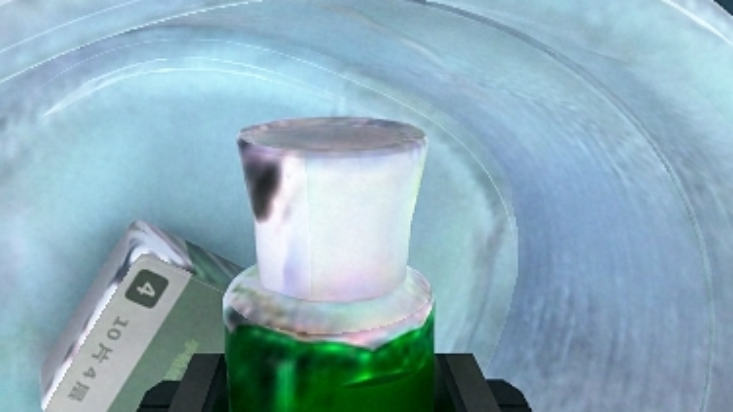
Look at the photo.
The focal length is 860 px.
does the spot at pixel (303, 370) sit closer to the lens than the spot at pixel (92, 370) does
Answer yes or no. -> yes
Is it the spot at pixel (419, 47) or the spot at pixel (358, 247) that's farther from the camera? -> The spot at pixel (419, 47) is more distant.
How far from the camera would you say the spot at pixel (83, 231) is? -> Roughly 214 mm.
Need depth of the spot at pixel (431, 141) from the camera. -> That's 242 mm.
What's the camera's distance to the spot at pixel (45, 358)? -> Close to 224 mm.
